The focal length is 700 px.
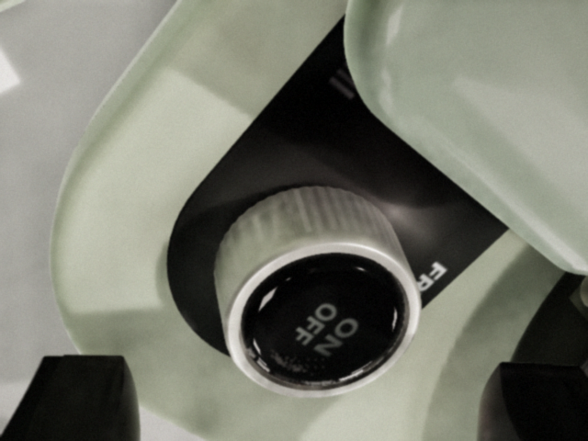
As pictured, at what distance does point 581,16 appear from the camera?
0.223 feet

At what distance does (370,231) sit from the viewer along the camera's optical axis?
109 millimetres

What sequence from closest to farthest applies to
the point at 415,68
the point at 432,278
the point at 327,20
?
the point at 415,68, the point at 327,20, the point at 432,278

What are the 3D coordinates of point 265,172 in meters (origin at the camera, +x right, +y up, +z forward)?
(-0.005, 0.008, 0.116)

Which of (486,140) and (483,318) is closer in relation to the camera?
(486,140)

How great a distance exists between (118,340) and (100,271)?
15mm

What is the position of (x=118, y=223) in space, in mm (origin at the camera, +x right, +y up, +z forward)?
(-29, -1, 117)

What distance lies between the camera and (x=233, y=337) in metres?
0.11

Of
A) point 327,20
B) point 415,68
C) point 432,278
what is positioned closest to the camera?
point 415,68

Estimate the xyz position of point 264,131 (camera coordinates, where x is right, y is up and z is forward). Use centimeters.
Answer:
(-0.5, 1.4, 11.2)

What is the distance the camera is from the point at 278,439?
0.15 meters

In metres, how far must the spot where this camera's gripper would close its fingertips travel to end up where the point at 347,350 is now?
0.01

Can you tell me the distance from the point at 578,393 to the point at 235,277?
0.05 metres

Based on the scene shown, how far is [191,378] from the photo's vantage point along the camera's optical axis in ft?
0.45

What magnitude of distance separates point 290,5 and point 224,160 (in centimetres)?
2.7

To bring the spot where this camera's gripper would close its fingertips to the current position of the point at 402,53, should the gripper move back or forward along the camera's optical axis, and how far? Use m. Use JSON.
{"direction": "back", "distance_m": 0.048}

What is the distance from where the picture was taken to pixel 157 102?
0.354 ft

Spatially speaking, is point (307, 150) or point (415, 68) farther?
point (307, 150)

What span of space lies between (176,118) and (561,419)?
71mm

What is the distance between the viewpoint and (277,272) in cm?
10.5

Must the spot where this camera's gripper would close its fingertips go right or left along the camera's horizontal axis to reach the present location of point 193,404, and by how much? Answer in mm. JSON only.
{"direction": "left", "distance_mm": 22}

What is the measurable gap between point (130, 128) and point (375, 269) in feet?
0.14

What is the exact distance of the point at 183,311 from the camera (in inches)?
5.03

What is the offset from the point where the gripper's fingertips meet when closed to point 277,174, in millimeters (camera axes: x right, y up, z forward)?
(-4, 36, 3)

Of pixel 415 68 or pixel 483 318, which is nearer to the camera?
pixel 415 68

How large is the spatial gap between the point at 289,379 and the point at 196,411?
35 millimetres

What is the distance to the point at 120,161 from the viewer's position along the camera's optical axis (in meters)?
0.11
